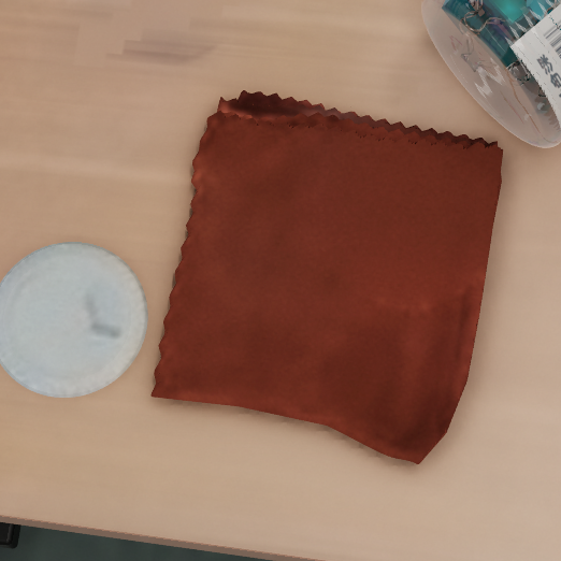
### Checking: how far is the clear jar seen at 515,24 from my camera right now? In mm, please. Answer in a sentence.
I'd say 804 millimeters.

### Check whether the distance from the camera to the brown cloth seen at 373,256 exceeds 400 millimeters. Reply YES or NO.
YES

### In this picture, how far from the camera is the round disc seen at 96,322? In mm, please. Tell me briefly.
Around 877 millimeters.

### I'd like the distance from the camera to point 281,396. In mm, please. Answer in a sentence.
It's 854 millimeters away.

